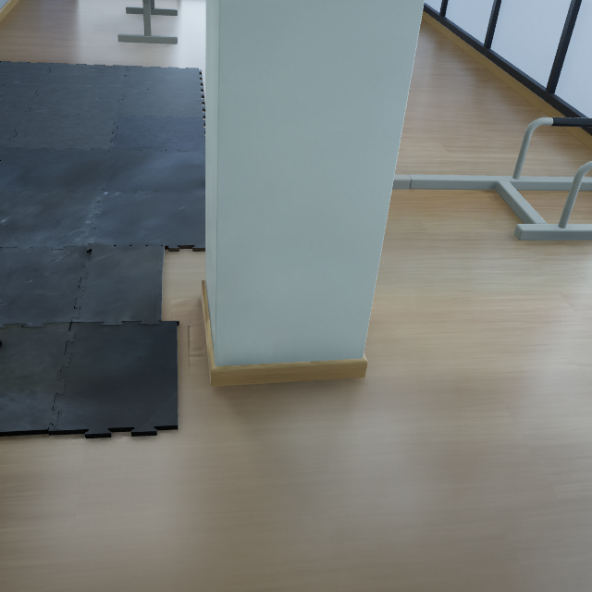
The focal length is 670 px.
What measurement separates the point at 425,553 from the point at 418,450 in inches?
12.73

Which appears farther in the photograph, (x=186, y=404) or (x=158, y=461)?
(x=186, y=404)

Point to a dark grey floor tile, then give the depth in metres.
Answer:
[101,375], 1.970 metres

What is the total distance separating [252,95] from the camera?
5.016 feet

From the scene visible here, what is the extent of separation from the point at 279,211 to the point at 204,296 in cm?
64.5

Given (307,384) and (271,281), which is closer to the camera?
(271,281)

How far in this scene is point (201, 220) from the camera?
2.797 metres

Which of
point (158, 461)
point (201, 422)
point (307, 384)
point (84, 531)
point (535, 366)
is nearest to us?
point (84, 531)

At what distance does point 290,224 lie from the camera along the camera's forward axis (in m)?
1.738

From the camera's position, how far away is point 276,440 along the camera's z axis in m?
1.832

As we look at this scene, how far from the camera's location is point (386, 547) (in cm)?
158.0

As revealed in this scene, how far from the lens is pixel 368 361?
2.145 m

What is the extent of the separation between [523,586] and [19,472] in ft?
4.057

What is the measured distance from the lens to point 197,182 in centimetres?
309.5

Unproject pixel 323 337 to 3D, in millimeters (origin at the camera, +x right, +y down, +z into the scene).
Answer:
(80, 121, 1973)

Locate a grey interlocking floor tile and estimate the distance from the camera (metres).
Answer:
(50, 286), 2.322 metres

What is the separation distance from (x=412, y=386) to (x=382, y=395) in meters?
0.109

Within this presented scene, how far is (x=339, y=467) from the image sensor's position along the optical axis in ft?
5.807

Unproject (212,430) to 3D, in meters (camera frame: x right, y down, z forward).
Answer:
(-0.230, 0.370, 1.845)
